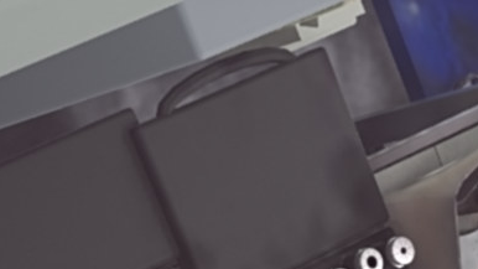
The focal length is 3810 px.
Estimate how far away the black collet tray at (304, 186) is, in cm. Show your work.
Actual span ≈ 22.0 cm
Edges: (215, 61), (294, 267)
Apparent span = √((294 − 215)² + (267 − 61)²) = 221 px
Depth = focal length × actual span / apparent span = 3810 × 22.0 / 221 = 379.3 cm
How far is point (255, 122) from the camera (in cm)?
382.4
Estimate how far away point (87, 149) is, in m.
3.716
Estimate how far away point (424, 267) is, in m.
3.928
